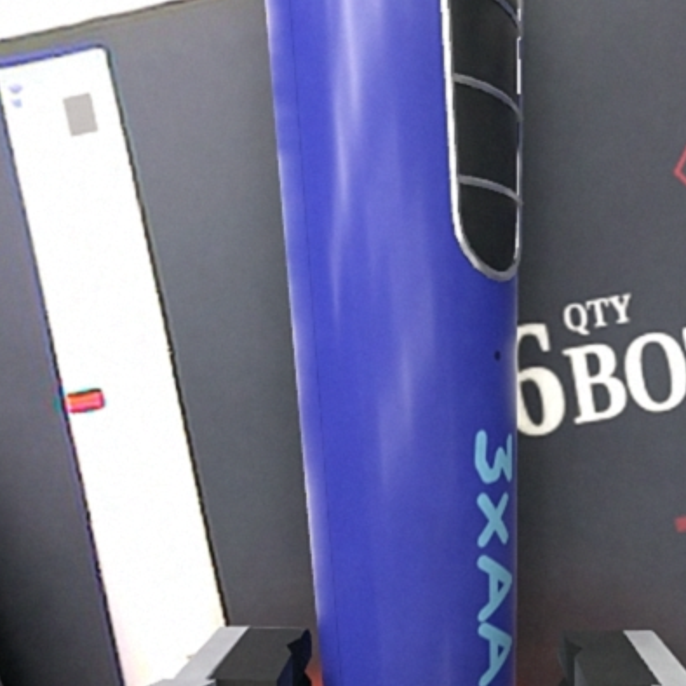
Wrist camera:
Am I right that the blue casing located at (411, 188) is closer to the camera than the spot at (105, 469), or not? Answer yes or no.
yes
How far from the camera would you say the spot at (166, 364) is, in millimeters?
114
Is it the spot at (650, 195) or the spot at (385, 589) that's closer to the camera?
spot at (385, 589)
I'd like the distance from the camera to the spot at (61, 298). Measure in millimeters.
119
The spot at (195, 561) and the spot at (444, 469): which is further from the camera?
spot at (195, 561)
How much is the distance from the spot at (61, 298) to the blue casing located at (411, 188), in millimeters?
87
